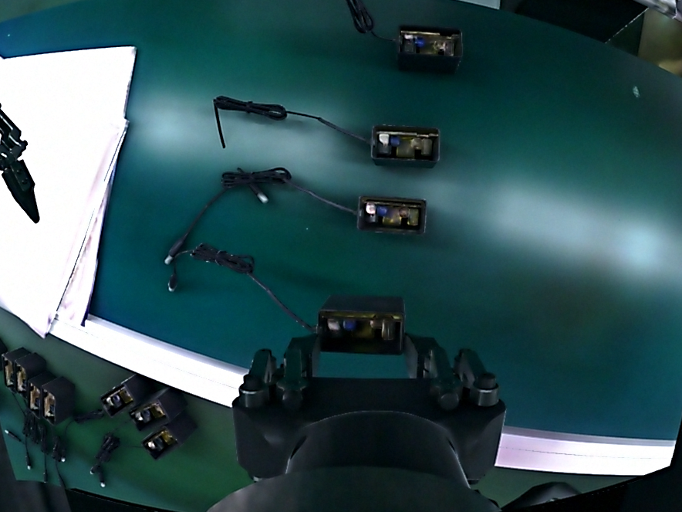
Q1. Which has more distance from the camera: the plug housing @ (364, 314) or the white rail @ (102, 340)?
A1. the white rail

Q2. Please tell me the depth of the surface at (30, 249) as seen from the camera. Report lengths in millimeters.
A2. 373 mm

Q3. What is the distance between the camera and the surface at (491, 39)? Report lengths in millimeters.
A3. 291 mm

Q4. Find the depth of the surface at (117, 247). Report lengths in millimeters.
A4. 363 mm

